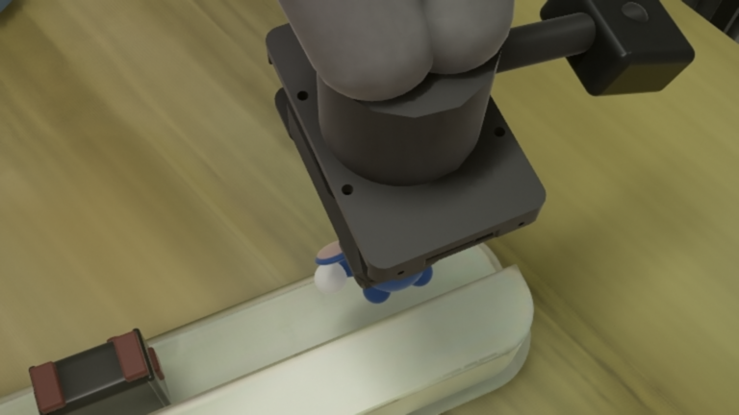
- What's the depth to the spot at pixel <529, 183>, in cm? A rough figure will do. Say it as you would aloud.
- thirty centimetres
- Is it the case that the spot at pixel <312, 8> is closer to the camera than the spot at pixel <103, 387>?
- yes
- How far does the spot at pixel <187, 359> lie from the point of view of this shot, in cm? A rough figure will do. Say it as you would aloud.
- forty-five centimetres
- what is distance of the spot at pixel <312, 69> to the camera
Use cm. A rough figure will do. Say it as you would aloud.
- thirty-two centimetres
